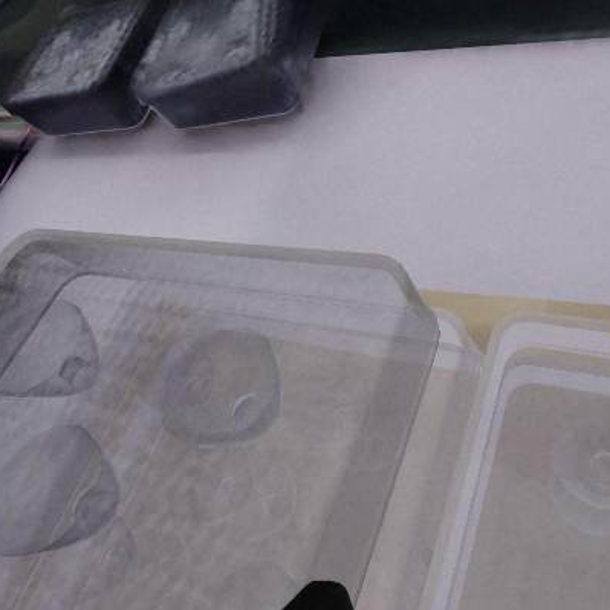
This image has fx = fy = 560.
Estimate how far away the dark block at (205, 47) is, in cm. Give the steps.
True size ≈ 11.8 cm
Opposite edges: (140, 58), (322, 30)
Size in the image = √((322 − 140)² + (58 − 30)²) = 184 px
Distance from the camera = focal length × true size ÷ size in the image = 560 × 11.8 ÷ 184 = 35.9 cm
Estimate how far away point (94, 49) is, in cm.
39.4
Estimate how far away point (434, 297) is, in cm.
17.1
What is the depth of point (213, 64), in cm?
33.3
